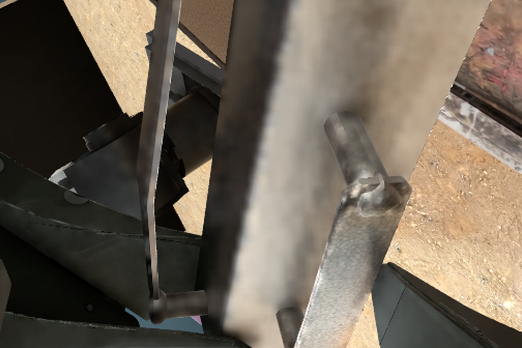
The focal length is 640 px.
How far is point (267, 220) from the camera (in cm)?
16.2
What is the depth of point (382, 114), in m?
0.139
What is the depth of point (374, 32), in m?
0.123
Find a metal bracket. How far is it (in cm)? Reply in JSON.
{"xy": [335, 25], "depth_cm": 12.1}
